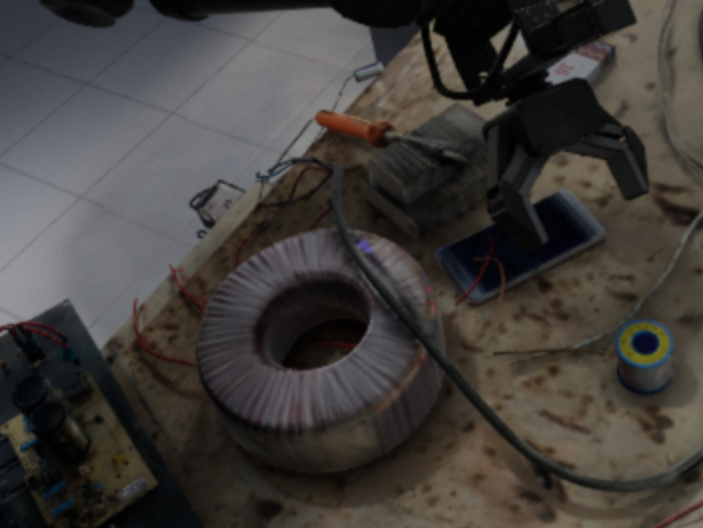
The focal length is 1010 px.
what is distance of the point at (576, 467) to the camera ~81.4 cm
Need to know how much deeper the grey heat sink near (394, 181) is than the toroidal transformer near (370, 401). ~17.9 cm
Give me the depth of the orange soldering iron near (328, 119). ~111.3 cm
